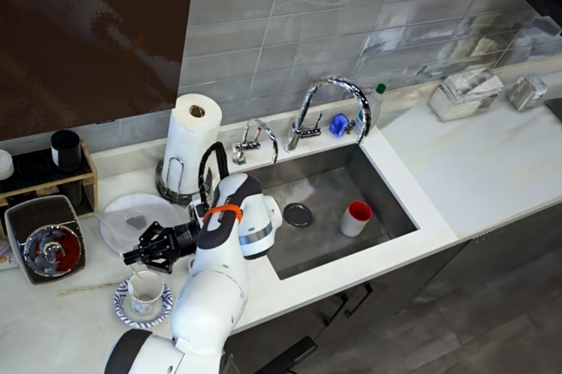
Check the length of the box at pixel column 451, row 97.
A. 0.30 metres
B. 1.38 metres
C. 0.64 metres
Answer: A. 0.30 metres
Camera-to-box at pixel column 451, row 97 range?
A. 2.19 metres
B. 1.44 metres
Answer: A. 2.19 metres
